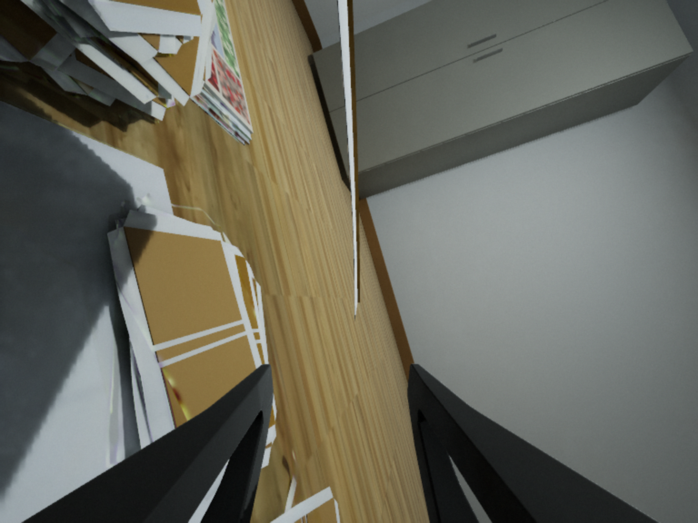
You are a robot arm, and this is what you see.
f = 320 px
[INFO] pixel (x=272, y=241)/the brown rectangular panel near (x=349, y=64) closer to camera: the brown rectangular panel near (x=349, y=64)
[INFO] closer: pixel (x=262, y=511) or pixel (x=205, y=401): pixel (x=205, y=401)
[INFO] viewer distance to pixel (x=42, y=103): 0.282 metres
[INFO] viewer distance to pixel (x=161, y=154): 0.416 metres
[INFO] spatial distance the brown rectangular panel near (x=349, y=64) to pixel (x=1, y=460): 0.285 metres
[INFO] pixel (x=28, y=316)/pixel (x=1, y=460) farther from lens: pixel (x=28, y=316)
